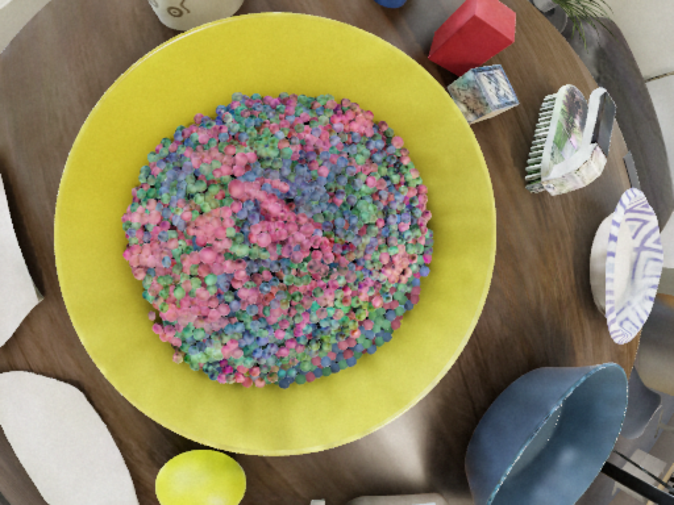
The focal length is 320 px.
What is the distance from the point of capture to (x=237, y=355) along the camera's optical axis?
0.130 meters

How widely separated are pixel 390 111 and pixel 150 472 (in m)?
0.263

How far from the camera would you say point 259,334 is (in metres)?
0.134

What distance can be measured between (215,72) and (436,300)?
0.141 metres

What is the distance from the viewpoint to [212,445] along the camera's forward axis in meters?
0.100

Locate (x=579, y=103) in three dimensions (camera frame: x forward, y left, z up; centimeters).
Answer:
(18.5, -19.7, 12.1)

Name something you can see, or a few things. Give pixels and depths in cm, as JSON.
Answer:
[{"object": "blue bowl", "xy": [541, 451], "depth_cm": 22.9}, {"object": "red block", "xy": [462, 40], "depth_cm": 15.2}, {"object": "yellow bowl", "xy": [92, 238], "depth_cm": 10.1}, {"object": "white patterned bowl", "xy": [632, 286], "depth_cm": 24.5}]

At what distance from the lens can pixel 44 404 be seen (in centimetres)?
13.1

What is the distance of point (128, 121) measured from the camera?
3.97 inches

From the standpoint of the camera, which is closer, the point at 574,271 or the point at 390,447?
the point at 390,447

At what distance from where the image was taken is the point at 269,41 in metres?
0.108

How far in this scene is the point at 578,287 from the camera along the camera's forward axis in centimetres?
22.7

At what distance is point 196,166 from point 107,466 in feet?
0.672

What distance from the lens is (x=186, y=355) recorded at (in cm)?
12.5

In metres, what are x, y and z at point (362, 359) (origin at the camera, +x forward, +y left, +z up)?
(0.145, -0.012, -0.051)

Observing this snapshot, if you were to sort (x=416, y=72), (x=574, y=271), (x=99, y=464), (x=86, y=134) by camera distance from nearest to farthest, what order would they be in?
(x=86, y=134), (x=416, y=72), (x=99, y=464), (x=574, y=271)

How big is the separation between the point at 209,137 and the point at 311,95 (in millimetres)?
52
